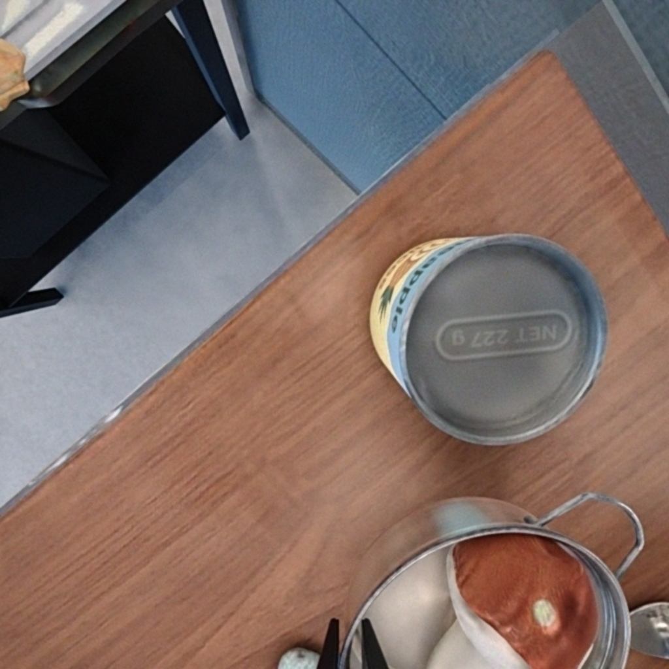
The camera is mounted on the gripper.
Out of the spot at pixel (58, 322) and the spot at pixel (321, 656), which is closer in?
spot at pixel (321, 656)
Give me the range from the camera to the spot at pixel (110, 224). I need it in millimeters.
849
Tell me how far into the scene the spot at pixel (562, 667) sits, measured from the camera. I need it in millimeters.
130
